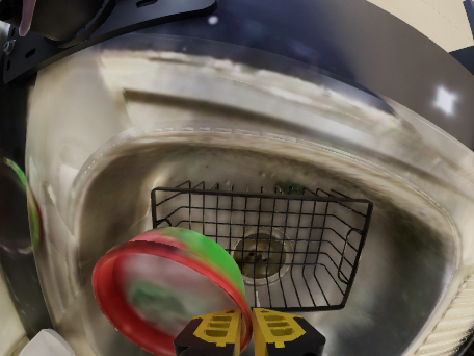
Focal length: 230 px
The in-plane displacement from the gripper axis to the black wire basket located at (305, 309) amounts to 86 millimetres to the right and 101 millimetres down.
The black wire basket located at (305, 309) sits 289 millimetres from the camera.
